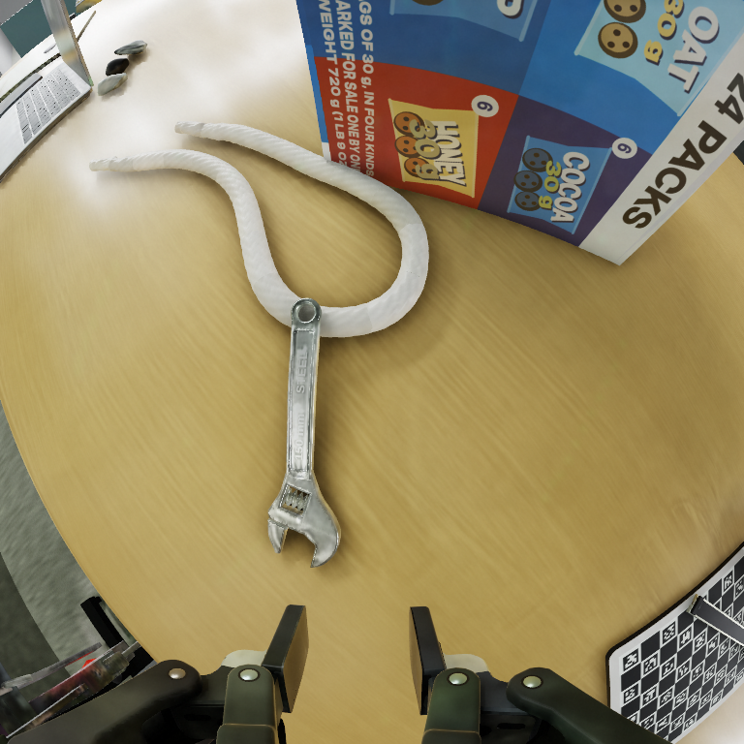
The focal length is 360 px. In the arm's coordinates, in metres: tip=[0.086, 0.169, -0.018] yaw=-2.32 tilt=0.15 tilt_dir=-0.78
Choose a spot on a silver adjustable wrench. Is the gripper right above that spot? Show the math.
Silver adjustable wrench: pixel (298, 428)
Spot straight below the gripper: (362, 567)
Error right in the picture ≈ -0.033 m
Error up in the picture ≈ 0.080 m
Picture right, in the arm's axes = (cos(yaw), sin(yaw)) = (cos(-2.32), sin(-2.32)) = (-0.681, -0.732)
Picture up, in the arm's axes = (-sin(yaw), cos(yaw)) = (0.732, -0.681)
Move = error right · picture right + error up · picture up = -0.033 · (-0.681, -0.732) + 0.080 · (0.732, -0.681) = (0.081, -0.030) m
Goal = tip + move = (0.086, 0.169) + (0.081, -0.030) = (0.167, 0.139) m
Distance to move = √(0.081² + (-0.030)²) = 0.086 m
Lined up (within 0.02 m)? 0.086 ≥ 0.02, so no
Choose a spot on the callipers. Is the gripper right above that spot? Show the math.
Callipers: pixel (702, 612)
Spot straight below the gripper: (362, 567)
Error right in the picture ≈ 0.270 m
Error up in the picture ≈ -0.088 m
Picture right, in the arm's axes = (cos(yaw), sin(yaw)) = (cos(-2.32), sin(-2.32)) = (-0.681, -0.732)
Picture up, in the arm's axes = (-sin(yaw), cos(yaw)) = (0.732, -0.681)
Move = error right · picture right + error up · picture up = 0.270 · (-0.681, -0.732) + (-0.088) · (0.732, -0.681) = (-0.248, -0.138) m
Goal = tip + move = (0.086, 0.169) + (-0.248, -0.138) = (-0.162, 0.031) m
Distance to move = √((-0.248)² + (-0.138)²) = 0.284 m
Lined up (within 0.02 m)? 0.284 ≥ 0.02, so no
